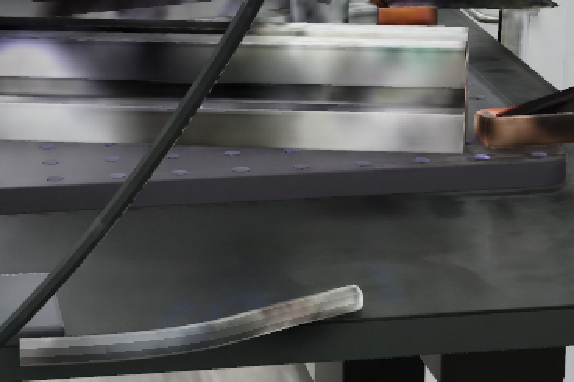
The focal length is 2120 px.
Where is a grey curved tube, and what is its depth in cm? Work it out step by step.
Position in the image: (138, 345)
Edges: (20, 359), (363, 304)
Size in the image = √((363 - 20)² + (359 - 304)²) = 347 px
Actual size ≈ 12.3 cm
Depth = focal length · actual size / size in the image = 2120 · 12.3 / 347 = 75.1 cm
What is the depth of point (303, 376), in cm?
297.5
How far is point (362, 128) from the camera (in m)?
0.895
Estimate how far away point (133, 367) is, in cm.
73.0
